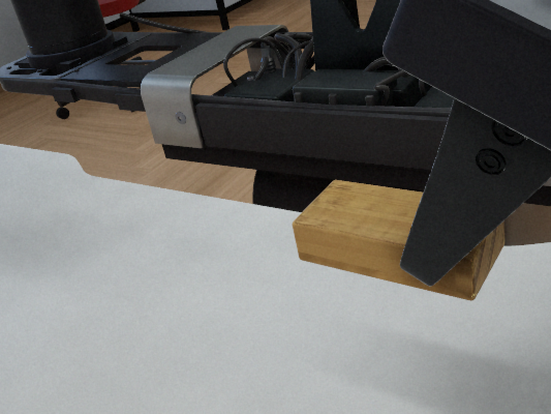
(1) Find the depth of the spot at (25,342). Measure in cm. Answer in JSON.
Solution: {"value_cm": 31.2}
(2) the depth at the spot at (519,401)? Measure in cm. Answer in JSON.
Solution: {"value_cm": 22.7}
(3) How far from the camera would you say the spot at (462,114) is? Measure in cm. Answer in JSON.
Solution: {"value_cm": 12.9}
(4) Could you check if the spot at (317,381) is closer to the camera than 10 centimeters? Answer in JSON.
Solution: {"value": false}
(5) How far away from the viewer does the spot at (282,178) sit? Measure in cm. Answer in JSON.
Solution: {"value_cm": 50.9}
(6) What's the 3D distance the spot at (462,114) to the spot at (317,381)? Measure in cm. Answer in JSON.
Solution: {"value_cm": 15.5}
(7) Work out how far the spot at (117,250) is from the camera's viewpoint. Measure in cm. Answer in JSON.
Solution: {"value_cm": 37.1}
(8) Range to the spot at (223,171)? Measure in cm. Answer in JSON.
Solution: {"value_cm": 216.3}
